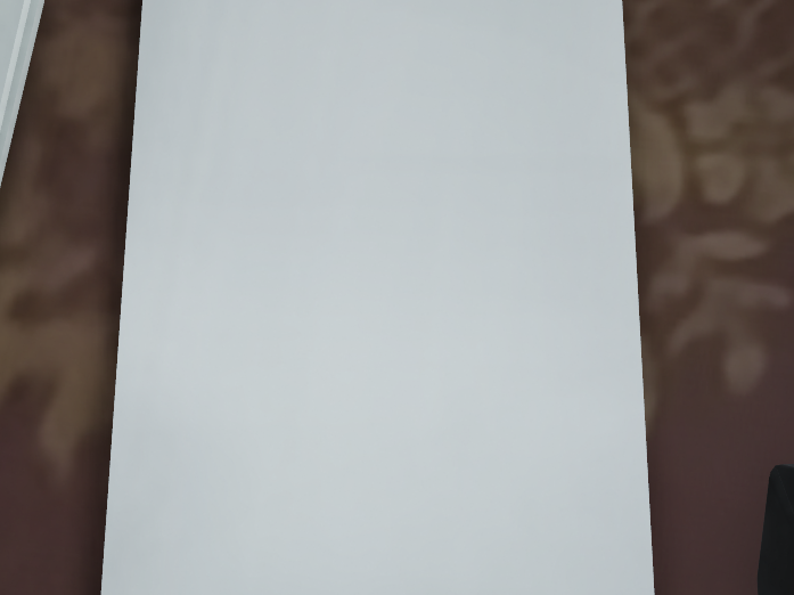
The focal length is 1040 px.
How much up or down, in tool terms, separates the jaws' aim from the spot at pixel (264, 143) in cm?
=> up: 2.3
Say whether the spot at pixel (702, 568) is less than 4 centimetres from the pincer tips.
=> No.
For alignment with the spot at pixel (264, 143), what lateral step should the arm take in cm?
=> left: 1.1
